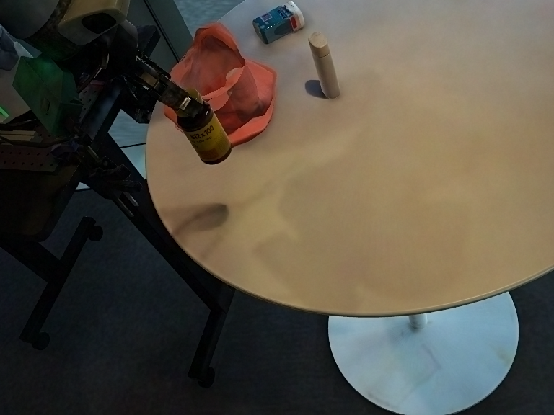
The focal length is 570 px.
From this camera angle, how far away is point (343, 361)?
1.828 m

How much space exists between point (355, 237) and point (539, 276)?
25.2cm

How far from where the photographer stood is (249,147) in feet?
3.332

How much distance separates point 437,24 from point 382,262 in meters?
0.522

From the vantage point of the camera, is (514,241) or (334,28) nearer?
(514,241)

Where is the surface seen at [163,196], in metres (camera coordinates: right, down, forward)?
(-0.200, -0.020, 1.002)

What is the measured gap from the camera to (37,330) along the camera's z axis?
2142 mm

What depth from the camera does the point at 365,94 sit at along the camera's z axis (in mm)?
1014

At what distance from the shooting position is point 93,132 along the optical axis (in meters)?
1.182

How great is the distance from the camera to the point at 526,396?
1626 mm

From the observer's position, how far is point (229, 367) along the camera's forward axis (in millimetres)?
1940

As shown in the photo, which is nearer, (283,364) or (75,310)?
(283,364)

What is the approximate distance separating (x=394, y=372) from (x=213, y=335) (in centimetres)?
59.6

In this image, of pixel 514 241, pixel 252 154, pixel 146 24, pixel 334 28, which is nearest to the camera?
pixel 514 241

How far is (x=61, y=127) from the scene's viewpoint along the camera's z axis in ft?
1.888

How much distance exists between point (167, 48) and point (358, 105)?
1.391 meters

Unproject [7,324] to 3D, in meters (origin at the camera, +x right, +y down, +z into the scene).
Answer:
(-1.107, 0.482, 2.333)
